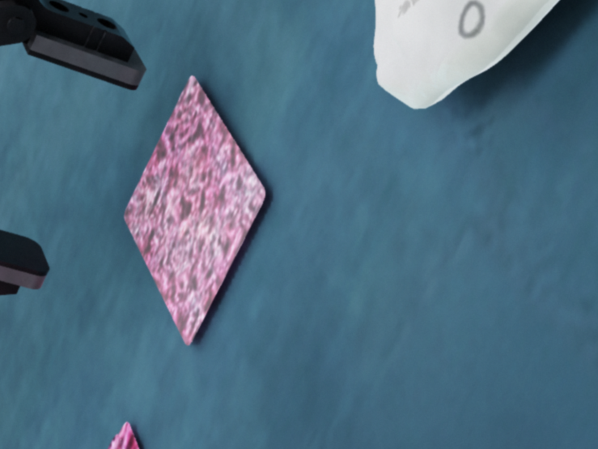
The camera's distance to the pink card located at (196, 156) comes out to 639 mm.
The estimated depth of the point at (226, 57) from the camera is 646 mm.
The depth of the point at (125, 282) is 668 mm.
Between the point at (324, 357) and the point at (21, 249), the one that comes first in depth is the point at (324, 357).
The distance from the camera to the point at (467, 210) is 498 mm.
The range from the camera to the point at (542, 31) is 489 mm.
